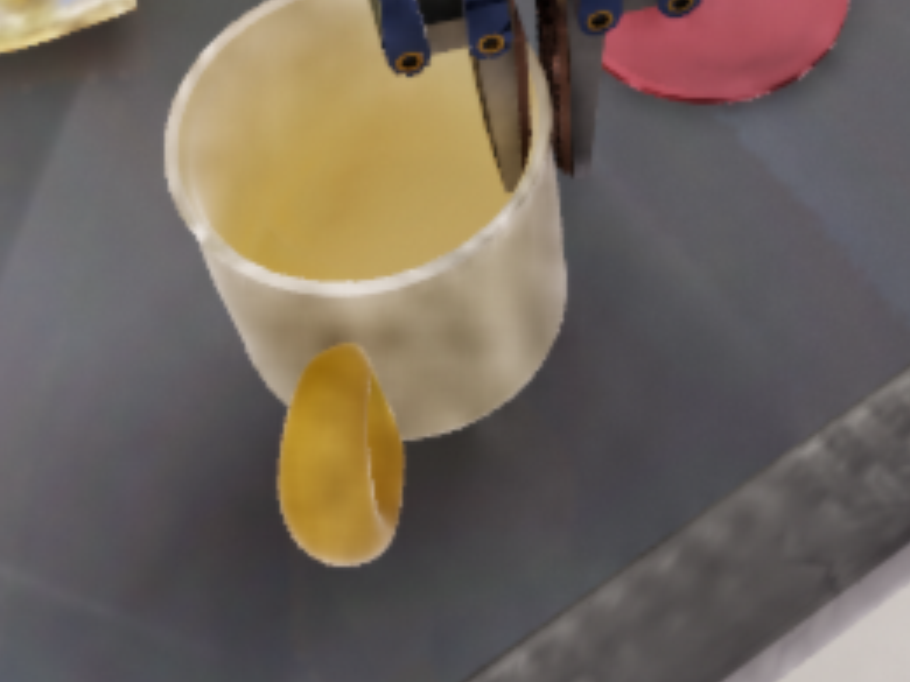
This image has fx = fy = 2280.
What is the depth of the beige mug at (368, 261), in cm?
55.4
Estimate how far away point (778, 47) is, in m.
0.699
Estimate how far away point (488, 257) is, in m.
0.527
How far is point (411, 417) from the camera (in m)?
0.572
